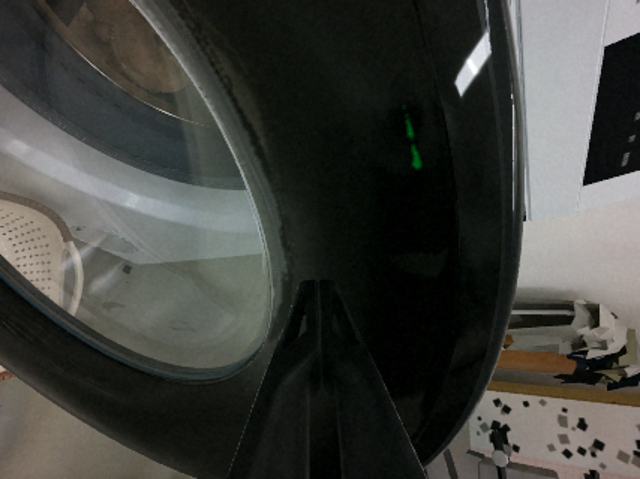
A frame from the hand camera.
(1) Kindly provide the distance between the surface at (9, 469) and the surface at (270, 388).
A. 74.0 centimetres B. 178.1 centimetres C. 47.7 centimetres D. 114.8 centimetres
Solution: A
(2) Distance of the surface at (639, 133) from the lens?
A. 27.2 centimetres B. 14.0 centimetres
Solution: A
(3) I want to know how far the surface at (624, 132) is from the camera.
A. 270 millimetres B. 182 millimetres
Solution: A
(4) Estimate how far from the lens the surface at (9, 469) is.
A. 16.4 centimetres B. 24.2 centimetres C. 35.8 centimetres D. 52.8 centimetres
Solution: D
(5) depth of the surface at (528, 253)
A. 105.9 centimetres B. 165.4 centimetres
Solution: B
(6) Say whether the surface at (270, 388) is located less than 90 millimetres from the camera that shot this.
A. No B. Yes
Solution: B
